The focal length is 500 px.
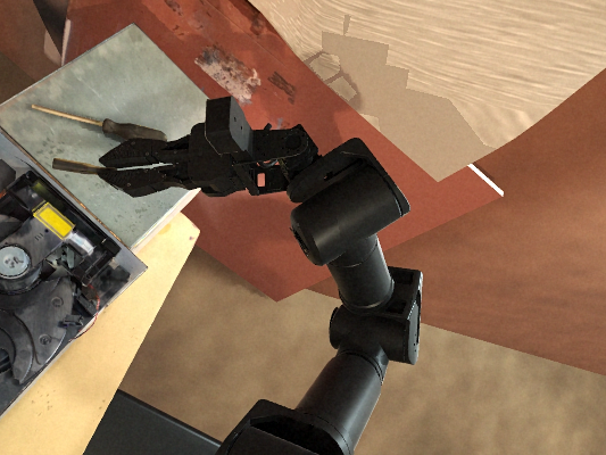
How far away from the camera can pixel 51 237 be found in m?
0.678

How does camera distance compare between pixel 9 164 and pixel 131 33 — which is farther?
pixel 131 33

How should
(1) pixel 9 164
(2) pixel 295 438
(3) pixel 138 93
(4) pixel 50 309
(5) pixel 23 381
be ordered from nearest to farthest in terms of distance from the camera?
(2) pixel 295 438 < (5) pixel 23 381 < (4) pixel 50 309 < (1) pixel 9 164 < (3) pixel 138 93

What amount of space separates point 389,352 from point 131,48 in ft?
2.089

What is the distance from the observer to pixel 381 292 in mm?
692

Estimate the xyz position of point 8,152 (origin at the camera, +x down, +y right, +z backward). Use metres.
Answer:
(-0.107, -0.423, -0.701)

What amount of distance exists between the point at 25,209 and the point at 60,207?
0.162 feet

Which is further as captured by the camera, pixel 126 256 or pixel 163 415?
pixel 163 415

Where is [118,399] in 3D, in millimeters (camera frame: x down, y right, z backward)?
(438, -468, -1253)

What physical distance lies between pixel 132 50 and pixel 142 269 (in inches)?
14.58

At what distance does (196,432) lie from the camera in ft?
4.333

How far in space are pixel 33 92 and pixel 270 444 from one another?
0.589m

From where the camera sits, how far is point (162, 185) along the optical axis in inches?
25.04

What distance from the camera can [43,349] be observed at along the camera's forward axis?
0.645m

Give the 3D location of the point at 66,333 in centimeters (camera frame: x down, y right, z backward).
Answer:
(14.5, -32.3, -67.0)

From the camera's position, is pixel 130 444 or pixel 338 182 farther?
pixel 130 444

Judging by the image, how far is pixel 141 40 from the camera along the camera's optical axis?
2.742ft

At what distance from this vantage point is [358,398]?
0.626m

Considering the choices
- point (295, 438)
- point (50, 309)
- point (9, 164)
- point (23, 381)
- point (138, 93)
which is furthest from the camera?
point (138, 93)

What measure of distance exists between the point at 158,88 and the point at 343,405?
576 mm

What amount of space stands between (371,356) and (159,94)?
0.535m

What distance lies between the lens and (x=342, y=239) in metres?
0.558

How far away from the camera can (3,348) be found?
24.61 inches
